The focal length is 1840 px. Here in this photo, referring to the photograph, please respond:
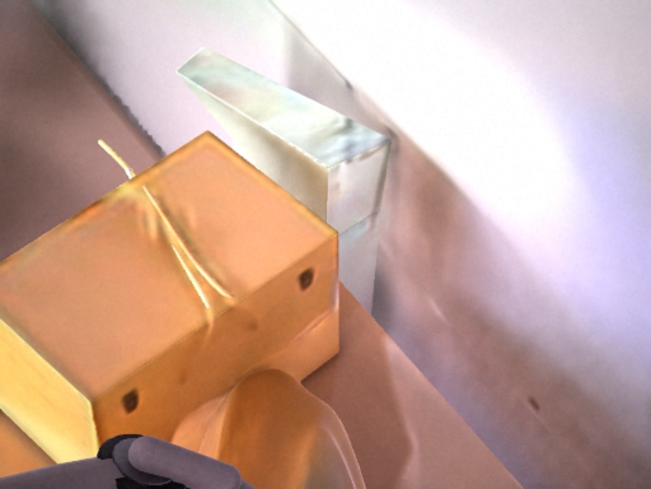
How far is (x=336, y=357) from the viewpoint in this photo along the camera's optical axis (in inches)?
93.81

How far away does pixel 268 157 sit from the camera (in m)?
2.49

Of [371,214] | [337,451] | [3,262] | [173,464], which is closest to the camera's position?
[173,464]

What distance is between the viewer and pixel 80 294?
7.019ft

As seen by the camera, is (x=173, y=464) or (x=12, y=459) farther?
(x=12, y=459)

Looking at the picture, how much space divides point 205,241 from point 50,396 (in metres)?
0.26

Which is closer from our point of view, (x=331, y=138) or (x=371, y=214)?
(x=331, y=138)

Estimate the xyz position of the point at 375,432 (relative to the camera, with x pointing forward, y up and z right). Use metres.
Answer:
(2.314, -0.236, 0.063)

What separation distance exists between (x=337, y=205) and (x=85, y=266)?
39.9 centimetres

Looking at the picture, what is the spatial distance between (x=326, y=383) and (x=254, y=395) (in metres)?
0.20

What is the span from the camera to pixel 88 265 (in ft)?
7.11

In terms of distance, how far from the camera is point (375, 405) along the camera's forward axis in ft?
7.67

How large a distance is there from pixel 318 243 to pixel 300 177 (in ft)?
0.79

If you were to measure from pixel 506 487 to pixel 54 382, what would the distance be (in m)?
0.58

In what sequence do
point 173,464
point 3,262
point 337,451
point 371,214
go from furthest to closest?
1. point 371,214
2. point 3,262
3. point 337,451
4. point 173,464

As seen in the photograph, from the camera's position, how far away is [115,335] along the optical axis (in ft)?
6.91

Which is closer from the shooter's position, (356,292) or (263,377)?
(263,377)

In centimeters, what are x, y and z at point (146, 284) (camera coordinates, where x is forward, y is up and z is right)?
(215.1, -4.7, -20.9)

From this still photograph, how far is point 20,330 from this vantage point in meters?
2.11

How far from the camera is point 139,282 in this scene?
2153 mm

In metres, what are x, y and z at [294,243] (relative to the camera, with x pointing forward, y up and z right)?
(2.194, 0.001, -0.037)

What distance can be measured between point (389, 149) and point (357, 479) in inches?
21.86

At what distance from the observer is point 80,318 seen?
2118mm
